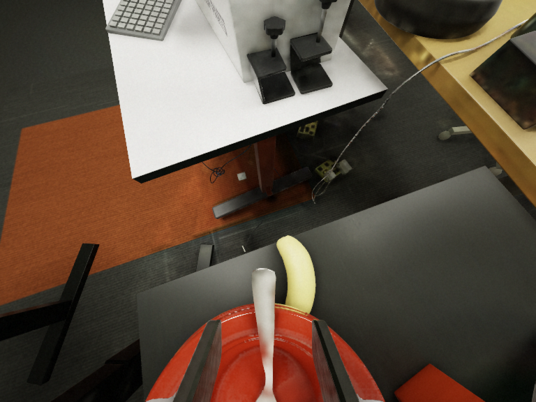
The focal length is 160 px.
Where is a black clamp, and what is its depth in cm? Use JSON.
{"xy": [306, 51], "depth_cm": 34.3}
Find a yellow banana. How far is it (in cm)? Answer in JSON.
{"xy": [291, 250], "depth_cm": 16.9}
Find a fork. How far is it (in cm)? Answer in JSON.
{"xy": [261, 287], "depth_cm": 10.7}
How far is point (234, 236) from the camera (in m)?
0.911
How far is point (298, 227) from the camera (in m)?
0.926
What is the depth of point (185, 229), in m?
0.927
